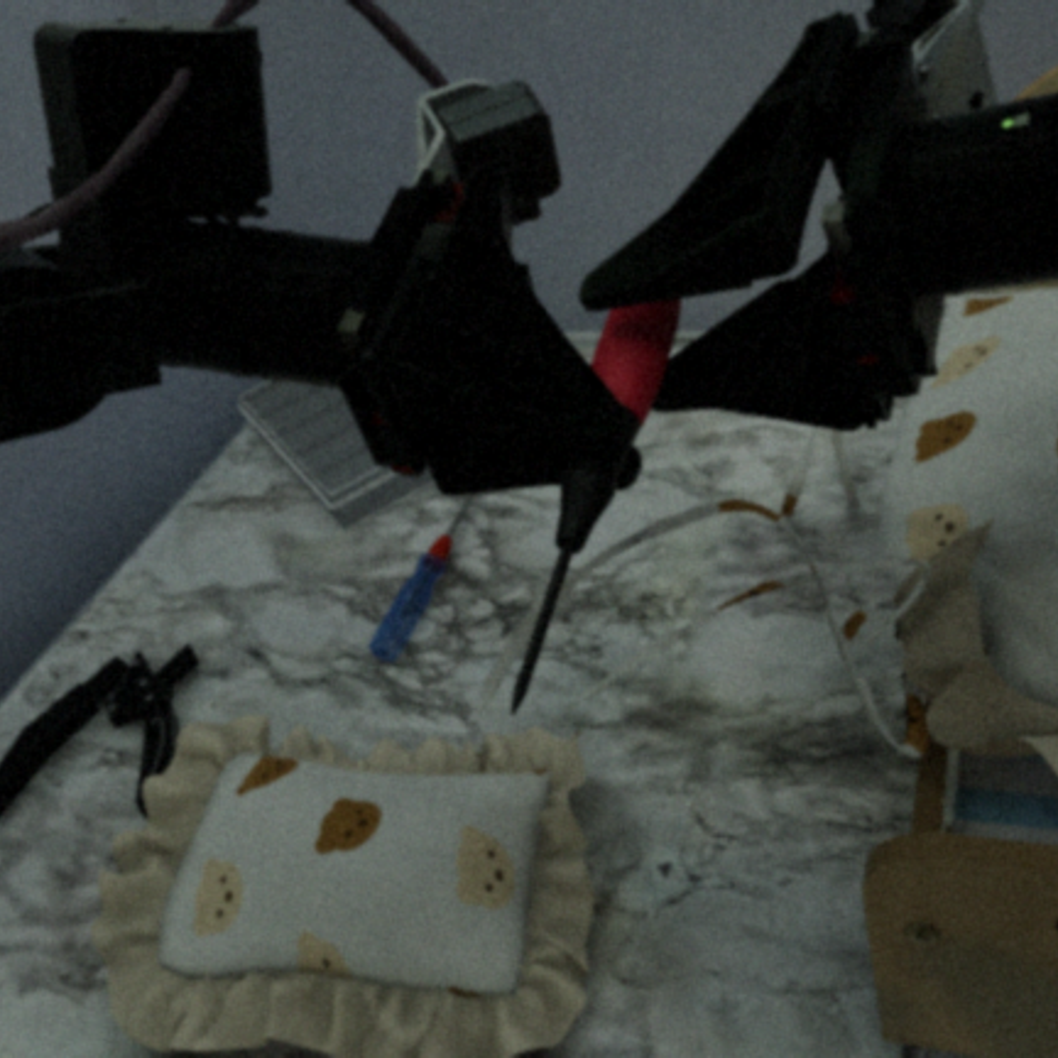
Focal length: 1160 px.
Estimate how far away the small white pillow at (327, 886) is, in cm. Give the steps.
Physical span: about 27.1 cm
Endpoints: (98, 880), (594, 894)
Apparent span = sqrt((594 - 98)^2 + (894 - 880)^2) = 496 px
Distance from the camera = focal length * physical span / apparent span = 1160 * 27.1 / 496 = 63.4 cm
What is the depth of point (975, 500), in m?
0.513
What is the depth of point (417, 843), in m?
0.588
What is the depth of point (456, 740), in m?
0.716
